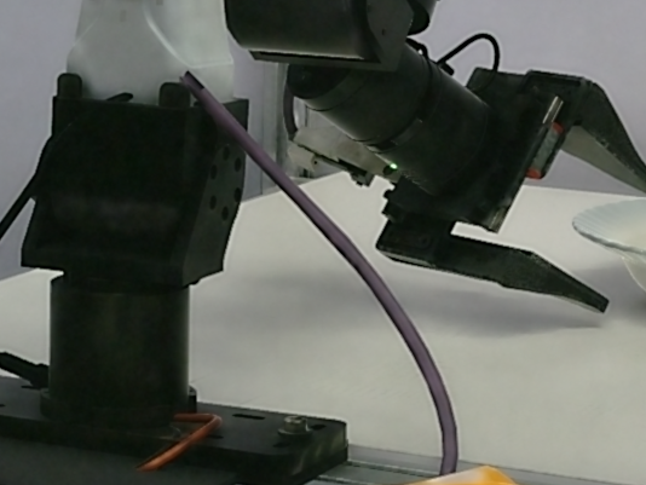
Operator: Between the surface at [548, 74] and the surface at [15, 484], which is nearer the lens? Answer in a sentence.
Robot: Pretty sure it's the surface at [15, 484].
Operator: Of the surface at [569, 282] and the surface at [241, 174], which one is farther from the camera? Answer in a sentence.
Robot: The surface at [569, 282] is deeper.
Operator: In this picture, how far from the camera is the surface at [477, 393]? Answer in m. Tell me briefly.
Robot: 1.36 metres, roughly.
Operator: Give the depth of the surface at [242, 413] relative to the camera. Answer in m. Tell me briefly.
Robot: 1.26 metres.
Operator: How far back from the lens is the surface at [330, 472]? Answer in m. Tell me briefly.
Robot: Roughly 1.23 metres.
